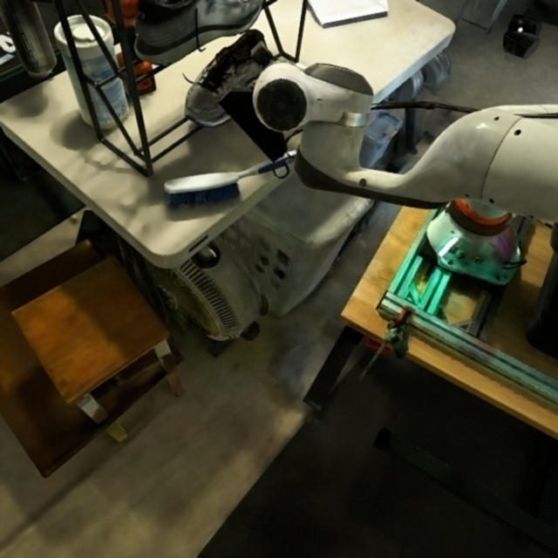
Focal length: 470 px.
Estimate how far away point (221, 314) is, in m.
1.390
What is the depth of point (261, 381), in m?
1.736
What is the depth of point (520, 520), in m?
0.635
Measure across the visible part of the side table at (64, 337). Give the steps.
True size ≈ 63.0 cm
Edge pixels: (28, 271), (122, 440)
Size in pixels = √((122 − 28)² + (440 − 271)²) = 193 px
